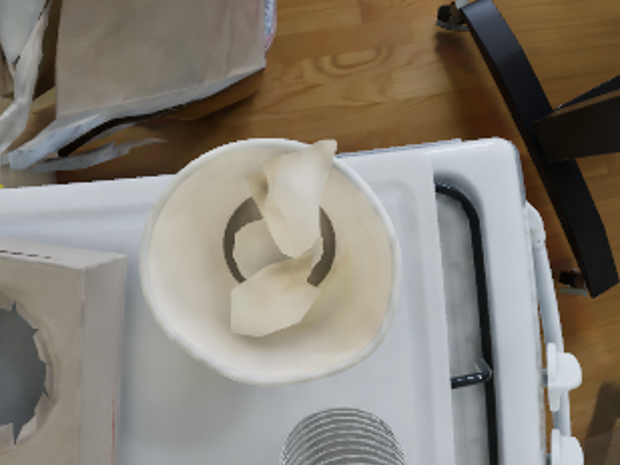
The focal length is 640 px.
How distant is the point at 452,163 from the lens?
37.1cm

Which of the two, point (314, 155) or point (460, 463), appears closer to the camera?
point (314, 155)

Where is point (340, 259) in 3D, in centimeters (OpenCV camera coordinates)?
(1.5, 1.3, 31.0)

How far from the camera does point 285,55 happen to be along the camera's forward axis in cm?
127.3

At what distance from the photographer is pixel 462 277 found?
15.24 inches

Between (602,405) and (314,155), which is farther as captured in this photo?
(602,405)

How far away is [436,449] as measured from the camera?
338mm

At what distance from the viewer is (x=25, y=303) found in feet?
0.825

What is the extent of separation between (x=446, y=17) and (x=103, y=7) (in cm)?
95.4

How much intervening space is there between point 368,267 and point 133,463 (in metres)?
0.187

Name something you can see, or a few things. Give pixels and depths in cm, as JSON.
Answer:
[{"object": "burner grate", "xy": [484, 315], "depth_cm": 37.5}]

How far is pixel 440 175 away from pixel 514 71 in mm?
866

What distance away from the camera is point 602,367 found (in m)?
1.346

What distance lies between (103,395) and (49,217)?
0.338 ft

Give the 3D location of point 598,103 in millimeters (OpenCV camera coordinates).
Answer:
(431, -181, 867)

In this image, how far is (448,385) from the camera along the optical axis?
1.104 ft

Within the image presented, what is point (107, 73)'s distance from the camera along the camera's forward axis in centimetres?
47.3
